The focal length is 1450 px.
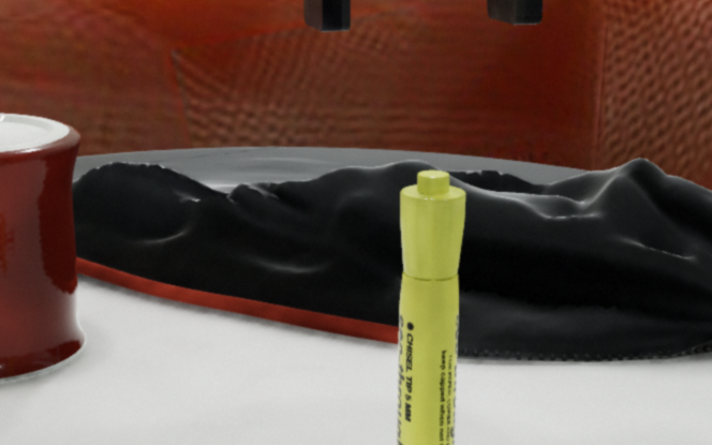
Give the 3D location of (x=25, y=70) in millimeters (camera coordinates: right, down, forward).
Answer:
(-319, -147, 1388)

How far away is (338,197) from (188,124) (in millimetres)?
824

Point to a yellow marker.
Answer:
(427, 301)

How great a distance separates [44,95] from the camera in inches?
55.12

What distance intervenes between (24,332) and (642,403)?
0.24 m

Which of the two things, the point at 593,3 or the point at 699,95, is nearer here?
the point at 699,95

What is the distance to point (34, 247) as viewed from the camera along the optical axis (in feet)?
1.87

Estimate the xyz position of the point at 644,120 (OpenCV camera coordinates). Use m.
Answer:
(0.325, -0.115, 1.659)

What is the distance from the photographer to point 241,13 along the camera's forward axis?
149.5 cm

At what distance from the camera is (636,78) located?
1.67m

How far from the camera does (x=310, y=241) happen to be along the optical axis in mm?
674

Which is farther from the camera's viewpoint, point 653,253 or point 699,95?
point 699,95

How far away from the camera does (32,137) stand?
1.921 ft

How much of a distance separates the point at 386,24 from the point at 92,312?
0.97 m

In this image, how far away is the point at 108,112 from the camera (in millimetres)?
1434

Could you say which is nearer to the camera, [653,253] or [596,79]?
[653,253]

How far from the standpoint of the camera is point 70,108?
1.41 metres

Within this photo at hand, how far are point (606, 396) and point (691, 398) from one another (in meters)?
0.03
